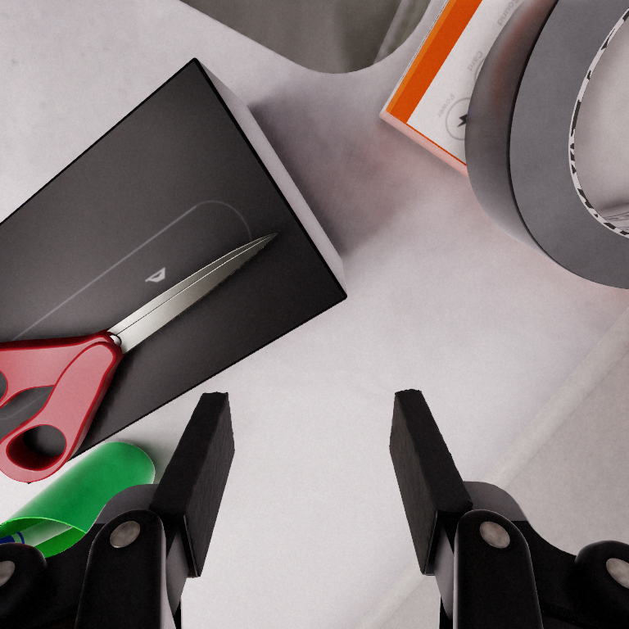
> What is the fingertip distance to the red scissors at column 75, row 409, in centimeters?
11.5 cm
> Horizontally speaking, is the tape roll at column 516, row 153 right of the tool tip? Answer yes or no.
Yes
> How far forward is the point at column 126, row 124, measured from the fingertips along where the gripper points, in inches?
2.1 in
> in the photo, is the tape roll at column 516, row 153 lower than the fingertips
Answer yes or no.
No
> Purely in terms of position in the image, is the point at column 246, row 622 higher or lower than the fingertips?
Lower
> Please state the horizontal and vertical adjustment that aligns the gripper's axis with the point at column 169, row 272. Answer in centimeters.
5.9 cm to the left, 3.3 cm up
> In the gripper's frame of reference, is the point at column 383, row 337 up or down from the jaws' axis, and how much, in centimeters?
3.5 cm down
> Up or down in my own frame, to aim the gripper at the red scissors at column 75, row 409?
Down
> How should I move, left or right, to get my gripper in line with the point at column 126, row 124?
Left
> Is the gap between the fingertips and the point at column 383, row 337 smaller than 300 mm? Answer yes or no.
Yes
